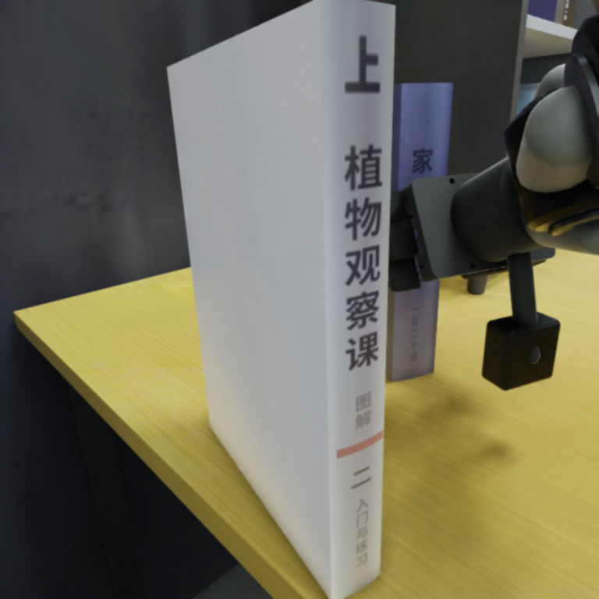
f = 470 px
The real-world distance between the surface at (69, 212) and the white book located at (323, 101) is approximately 61 cm.
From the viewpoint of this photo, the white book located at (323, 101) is 15 cm away.
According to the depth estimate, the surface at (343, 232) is 17 cm from the camera.
